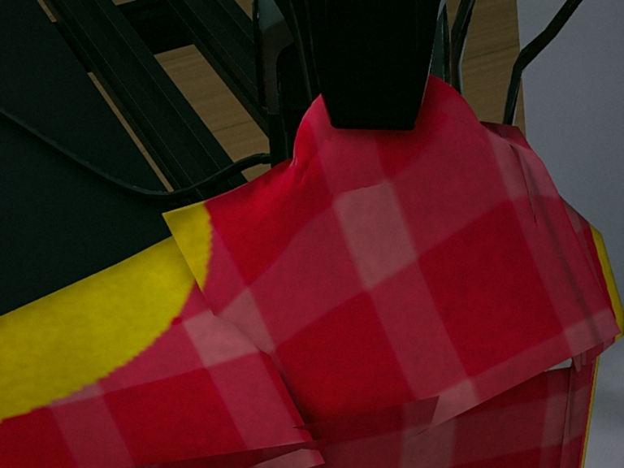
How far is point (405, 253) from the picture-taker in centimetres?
55.1

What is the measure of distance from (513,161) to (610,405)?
672 millimetres

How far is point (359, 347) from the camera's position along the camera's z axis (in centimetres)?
54.9

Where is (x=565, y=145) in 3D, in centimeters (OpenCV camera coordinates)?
(20.7, -7.2, 187.1)

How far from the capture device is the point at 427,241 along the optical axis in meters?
0.552

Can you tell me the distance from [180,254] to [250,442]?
0.184 ft

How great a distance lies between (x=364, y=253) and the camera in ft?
1.802

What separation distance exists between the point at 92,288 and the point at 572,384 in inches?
4.77

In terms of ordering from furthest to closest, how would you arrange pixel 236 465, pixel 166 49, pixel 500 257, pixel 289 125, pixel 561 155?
pixel 561 155, pixel 166 49, pixel 289 125, pixel 500 257, pixel 236 465

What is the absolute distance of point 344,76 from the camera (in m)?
0.543

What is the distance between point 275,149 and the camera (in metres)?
1.232

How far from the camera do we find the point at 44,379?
52.7 cm

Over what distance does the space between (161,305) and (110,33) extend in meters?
0.981

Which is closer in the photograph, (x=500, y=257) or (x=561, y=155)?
(x=500, y=257)

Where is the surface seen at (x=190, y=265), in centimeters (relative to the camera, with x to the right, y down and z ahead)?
(-2.9, 0.7, 54.9)

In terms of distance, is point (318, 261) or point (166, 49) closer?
point (318, 261)

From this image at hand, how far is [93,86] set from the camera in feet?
4.905
